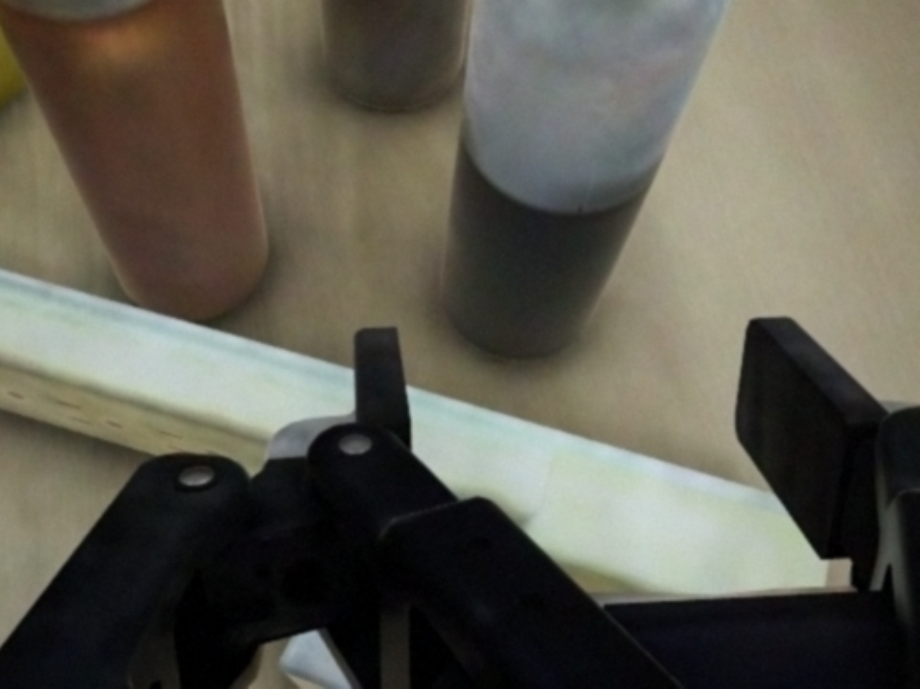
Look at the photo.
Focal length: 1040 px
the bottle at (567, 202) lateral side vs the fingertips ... right
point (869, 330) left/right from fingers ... right by 12.2 centimetres
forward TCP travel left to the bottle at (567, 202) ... 6.5 centimetres
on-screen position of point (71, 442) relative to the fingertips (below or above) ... below
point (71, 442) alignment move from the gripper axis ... left by 11.8 centimetres / down by 7.6 centimetres
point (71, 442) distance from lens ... 30.5 centimetres
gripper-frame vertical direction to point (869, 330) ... down
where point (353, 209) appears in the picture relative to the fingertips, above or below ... above
